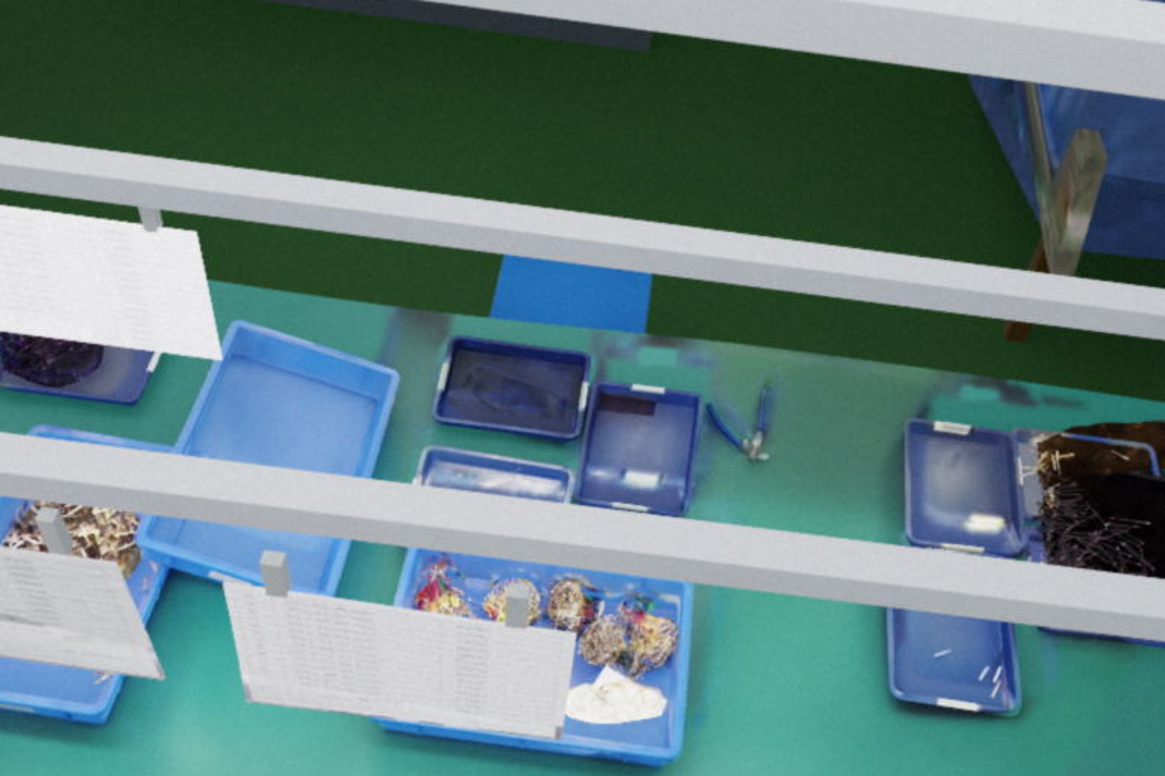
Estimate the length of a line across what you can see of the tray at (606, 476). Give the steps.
True size: about 16.3 cm
Edge pixels: (583, 441), (696, 456)
Size in pixels = sqrt((696 - 583)^2 + (456 - 441)^2) = 114 px
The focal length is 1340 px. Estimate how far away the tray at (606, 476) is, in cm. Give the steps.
Distance = focal length * true size / size in pixels = 1340 * 16.3 / 114 = 191.6 cm
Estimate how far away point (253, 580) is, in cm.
164.3
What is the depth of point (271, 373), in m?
1.910
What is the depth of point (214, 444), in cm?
180.3
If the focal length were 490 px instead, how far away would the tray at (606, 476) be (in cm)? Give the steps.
Distance = focal length * true size / size in pixels = 490 * 16.3 / 114 = 70.1 cm
